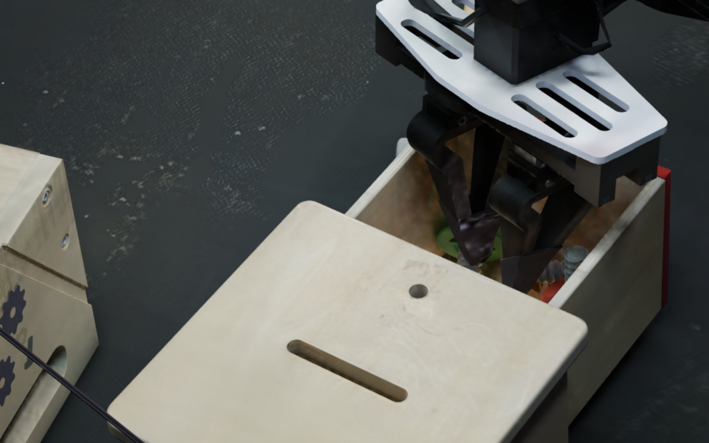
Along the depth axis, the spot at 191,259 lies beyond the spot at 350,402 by 216 millimeters.
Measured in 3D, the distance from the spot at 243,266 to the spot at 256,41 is 292 millimeters.
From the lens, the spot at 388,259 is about 1102 millimeters away.
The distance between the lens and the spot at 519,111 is 1073 millimeters.
